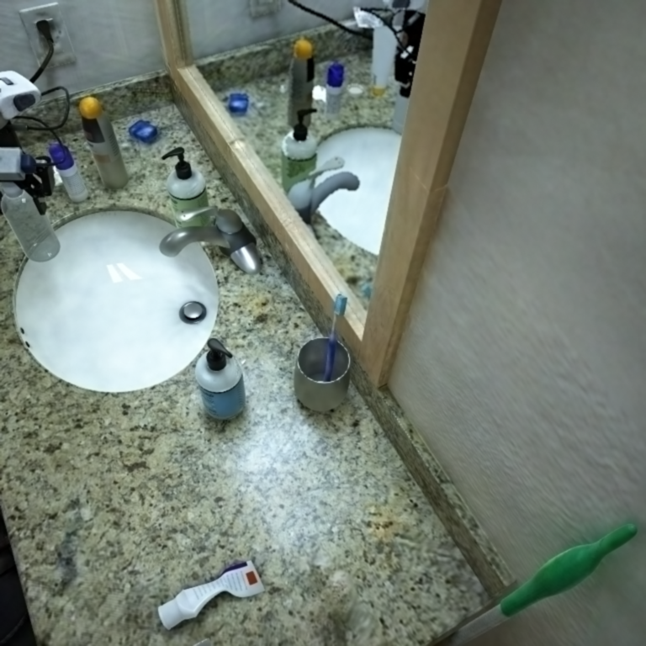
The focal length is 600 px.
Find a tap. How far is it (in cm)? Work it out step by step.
Pixel: (246, 253)
Endpoints: (170, 232), (257, 250)
Size in the image = sqrt((257 - 170)**2 + (250 - 232)**2) = 89 px
Real size ~ 16.2 cm
Distance = focal length * real size / size in the image = 600 * 16.2 / 89 = 109.2 cm
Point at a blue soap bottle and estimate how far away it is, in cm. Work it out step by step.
Pixel: (222, 386)
Endpoints: (198, 387), (243, 381)
Size in the image = sqrt((243 - 198)**2 + (387 - 381)**2) = 45 px
Real size ~ 6.6 cm
Distance = focal length * real size / size in the image = 600 * 6.6 / 45 = 88.0 cm
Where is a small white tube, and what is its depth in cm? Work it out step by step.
Pixel: (246, 581)
Endpoints: (159, 614), (257, 574)
Size in the image = sqrt((257 - 159)**2 + (614 - 574)**2) = 106 px
Real size ~ 13.3 cm
Distance = focal length * real size / size in the image = 600 * 13.3 / 106 = 75.3 cm
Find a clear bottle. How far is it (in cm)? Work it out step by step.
Pixel: (35, 243)
Endpoints: (14, 233), (47, 216)
Size in the image = sqrt((47 - 14)**2 + (233 - 216)**2) = 37 px
Real size ~ 5.9 cm
Distance = focal length * real size / size in the image = 600 * 5.9 / 37 = 95.7 cm
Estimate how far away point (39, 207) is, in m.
0.964
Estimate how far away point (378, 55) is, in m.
0.586
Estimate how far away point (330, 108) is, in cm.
71.9
